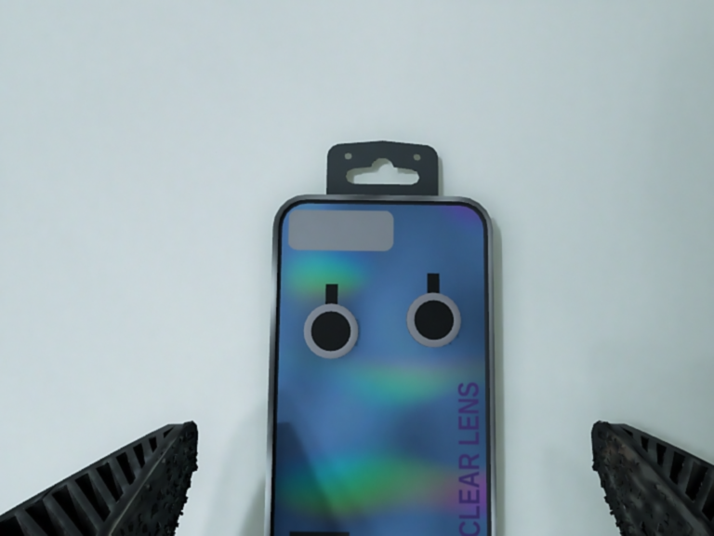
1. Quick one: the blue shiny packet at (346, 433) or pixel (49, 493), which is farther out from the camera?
the blue shiny packet at (346, 433)
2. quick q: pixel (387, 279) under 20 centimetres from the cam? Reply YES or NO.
YES
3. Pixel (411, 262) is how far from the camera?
13.6 centimetres
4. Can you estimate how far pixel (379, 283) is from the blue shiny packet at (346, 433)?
3.7 centimetres
